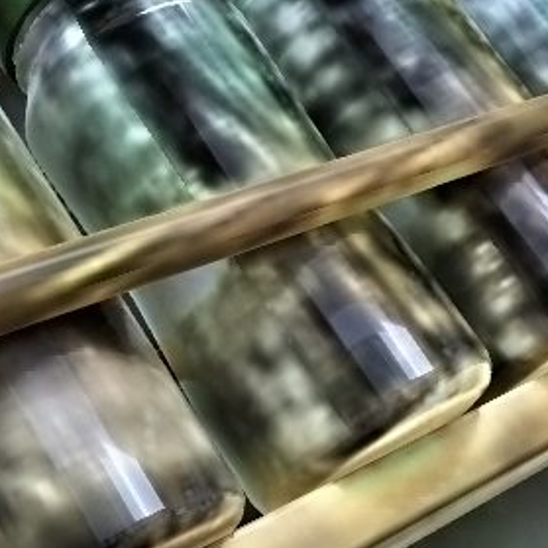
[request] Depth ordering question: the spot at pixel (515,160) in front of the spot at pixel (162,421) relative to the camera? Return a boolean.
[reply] False
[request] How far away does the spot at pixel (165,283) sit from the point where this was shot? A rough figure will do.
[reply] 7 inches.
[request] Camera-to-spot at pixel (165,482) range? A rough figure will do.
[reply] 6 inches.
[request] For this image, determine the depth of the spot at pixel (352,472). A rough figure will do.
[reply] 7 inches.
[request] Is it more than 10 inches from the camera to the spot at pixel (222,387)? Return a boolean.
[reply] False
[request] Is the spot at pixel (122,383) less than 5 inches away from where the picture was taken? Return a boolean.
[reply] False
